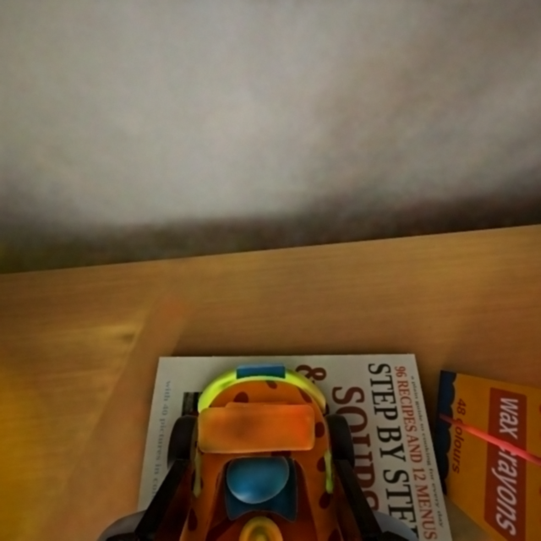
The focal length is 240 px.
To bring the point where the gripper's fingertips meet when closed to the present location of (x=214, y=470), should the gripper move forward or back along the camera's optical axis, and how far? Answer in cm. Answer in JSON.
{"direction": "back", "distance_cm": 1.7}

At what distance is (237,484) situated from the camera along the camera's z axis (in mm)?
95

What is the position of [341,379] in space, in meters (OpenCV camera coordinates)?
(0.048, 0.073, 0.161)

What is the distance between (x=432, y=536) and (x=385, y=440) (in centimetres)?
4.8

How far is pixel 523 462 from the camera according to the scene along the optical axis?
0.110 m

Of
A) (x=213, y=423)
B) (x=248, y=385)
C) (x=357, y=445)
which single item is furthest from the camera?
(x=357, y=445)

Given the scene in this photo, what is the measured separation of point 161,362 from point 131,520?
0.088 meters

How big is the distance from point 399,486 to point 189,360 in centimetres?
14.9

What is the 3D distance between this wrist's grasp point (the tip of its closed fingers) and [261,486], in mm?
29

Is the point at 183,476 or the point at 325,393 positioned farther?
the point at 325,393

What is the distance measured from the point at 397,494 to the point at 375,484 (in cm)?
1.3

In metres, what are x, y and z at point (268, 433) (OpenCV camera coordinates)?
(-0.001, 0.064, 0.095)

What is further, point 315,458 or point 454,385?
point 454,385

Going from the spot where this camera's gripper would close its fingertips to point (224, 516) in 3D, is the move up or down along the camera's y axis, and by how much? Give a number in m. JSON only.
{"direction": "down", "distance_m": 0.019}

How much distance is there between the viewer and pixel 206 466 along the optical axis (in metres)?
0.103

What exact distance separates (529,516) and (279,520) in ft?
0.356

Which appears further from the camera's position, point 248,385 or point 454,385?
point 454,385

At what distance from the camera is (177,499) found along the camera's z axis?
0.309 feet

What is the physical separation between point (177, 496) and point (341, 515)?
0.219 feet

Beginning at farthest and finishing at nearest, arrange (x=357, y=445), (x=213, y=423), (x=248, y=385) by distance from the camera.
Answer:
1. (x=357, y=445)
2. (x=248, y=385)
3. (x=213, y=423)

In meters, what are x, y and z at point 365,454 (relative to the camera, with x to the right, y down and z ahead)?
(0.058, 0.113, 0.146)

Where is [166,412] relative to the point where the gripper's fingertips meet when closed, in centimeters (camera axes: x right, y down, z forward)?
(-6.3, -0.8, 3.5)

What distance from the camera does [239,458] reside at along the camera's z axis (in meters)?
0.104

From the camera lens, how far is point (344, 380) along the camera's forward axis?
160 mm

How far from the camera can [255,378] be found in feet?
0.432

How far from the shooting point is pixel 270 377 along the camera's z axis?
13.2 cm

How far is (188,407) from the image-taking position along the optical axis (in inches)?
6.08
